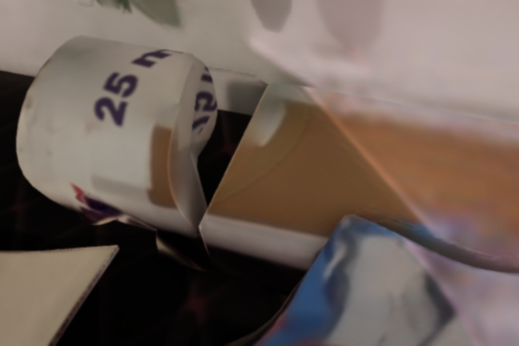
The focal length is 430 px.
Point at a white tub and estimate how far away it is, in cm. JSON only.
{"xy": [95, 94], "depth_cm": 20.6}
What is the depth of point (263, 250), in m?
0.206
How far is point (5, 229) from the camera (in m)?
0.258
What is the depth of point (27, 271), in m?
0.194
